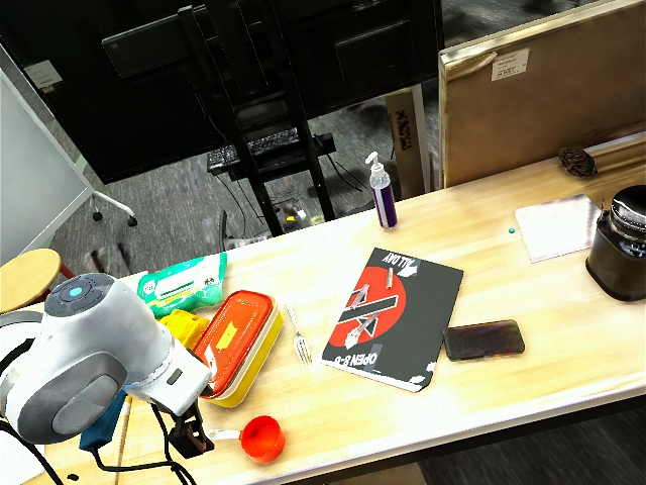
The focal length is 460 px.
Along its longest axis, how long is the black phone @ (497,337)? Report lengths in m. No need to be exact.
0.14 m

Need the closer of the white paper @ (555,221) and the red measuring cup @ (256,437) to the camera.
the red measuring cup

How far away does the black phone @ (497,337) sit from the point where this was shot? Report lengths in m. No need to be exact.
0.85 m

